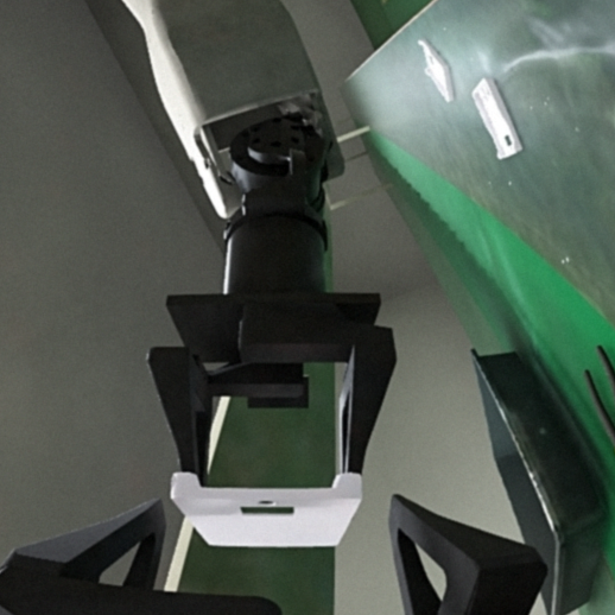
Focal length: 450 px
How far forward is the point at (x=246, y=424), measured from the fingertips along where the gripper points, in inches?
Still 15.3 in.
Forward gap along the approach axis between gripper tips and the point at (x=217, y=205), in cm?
Around 16.0 cm forward.
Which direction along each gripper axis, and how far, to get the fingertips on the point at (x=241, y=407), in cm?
Shift 5.9 cm left, 12.7 cm down and 39.9 cm forward.
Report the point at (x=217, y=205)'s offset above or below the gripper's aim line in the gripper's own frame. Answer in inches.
In the end effector's frame, the vertical correction needed to align with the point at (x=217, y=205) is 4.7 in up.
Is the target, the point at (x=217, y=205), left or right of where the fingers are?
Going by the photo, left.
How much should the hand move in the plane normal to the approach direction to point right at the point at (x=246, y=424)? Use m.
To center the point at (x=246, y=424) on the tool axis, the gripper moves 0.052 m left and 0.147 m down.
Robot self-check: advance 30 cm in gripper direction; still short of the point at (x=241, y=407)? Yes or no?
Yes.
